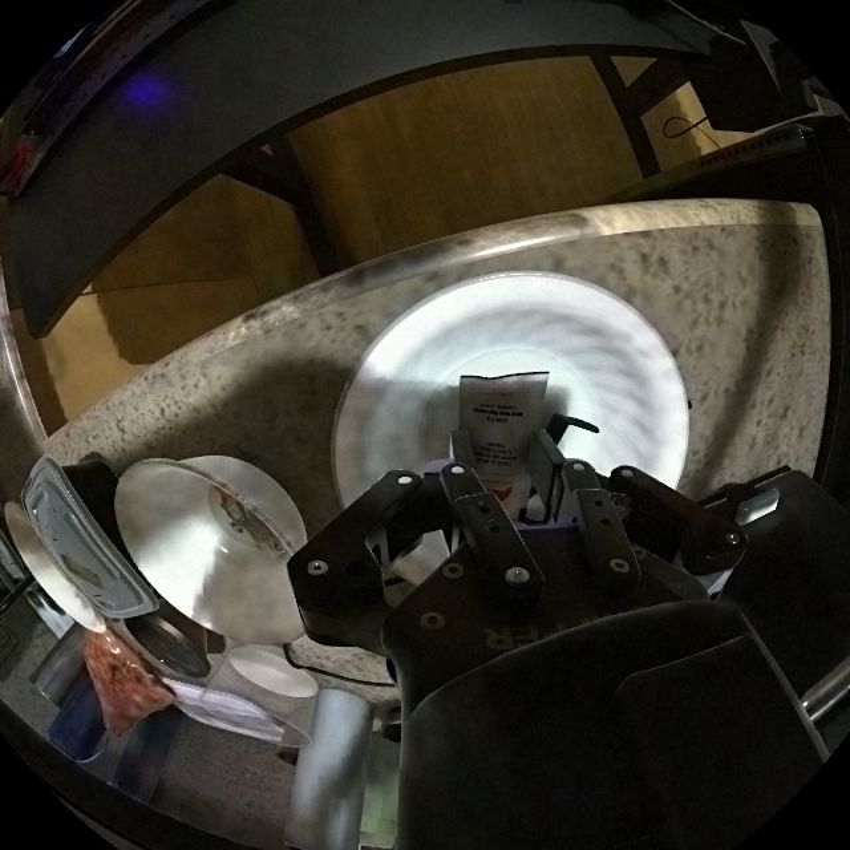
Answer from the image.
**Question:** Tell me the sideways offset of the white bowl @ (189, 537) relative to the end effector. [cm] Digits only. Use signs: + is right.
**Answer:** -21.0

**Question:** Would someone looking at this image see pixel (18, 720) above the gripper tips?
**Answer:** no

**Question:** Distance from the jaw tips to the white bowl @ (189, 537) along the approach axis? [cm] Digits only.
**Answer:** 1.5

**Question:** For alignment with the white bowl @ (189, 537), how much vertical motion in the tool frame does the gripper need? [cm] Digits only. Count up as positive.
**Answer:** -8.5

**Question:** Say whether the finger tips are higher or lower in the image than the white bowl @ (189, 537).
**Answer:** higher

